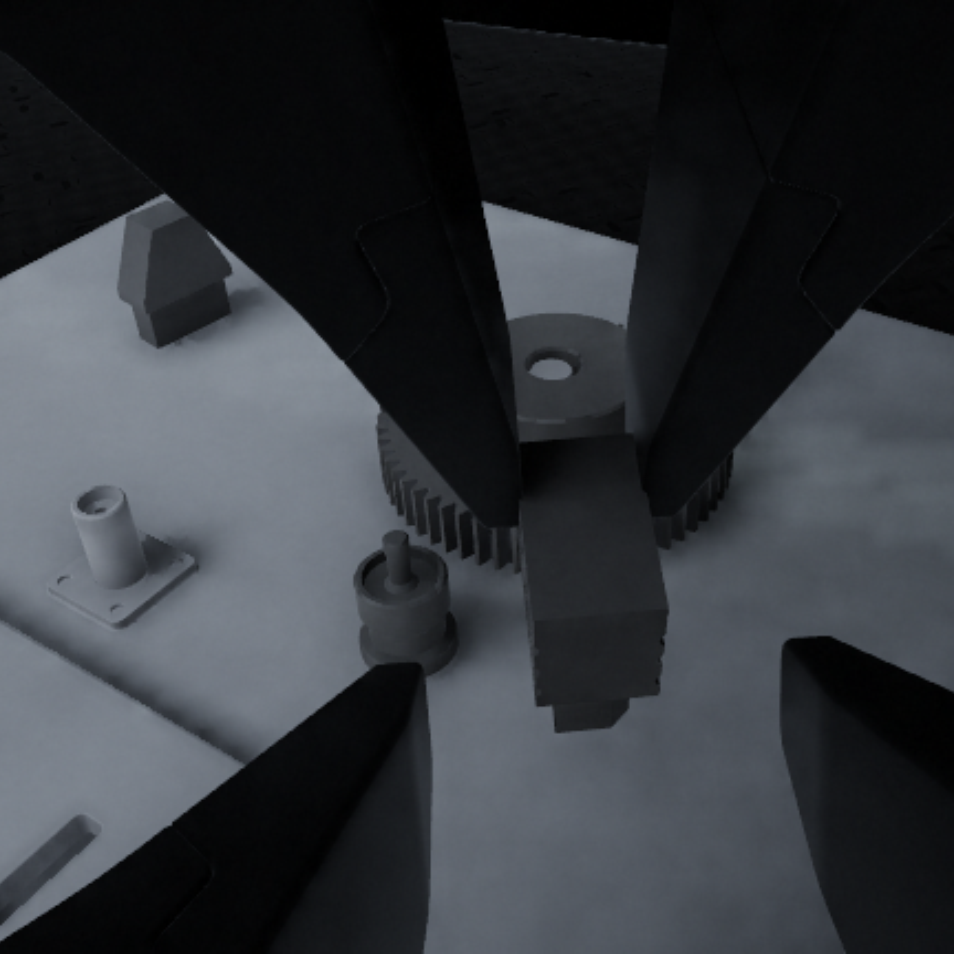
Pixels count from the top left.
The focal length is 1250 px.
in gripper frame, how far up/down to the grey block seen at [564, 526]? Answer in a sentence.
It's 1.3 cm up.
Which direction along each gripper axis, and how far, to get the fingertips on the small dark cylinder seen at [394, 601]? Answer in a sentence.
Go 2.4 cm left, 1.8 cm down and 6.5 cm forward.
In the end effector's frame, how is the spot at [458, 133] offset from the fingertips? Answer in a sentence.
Using the gripper's own axes, the move from the fingertips to the spot at [458, 133] is 1.2 cm left, 4.9 cm up and 1.0 cm forward.
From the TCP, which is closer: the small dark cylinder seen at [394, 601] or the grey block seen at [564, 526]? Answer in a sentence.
The grey block, it's closer.
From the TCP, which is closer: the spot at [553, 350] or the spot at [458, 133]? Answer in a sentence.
The spot at [458, 133], it's closer.
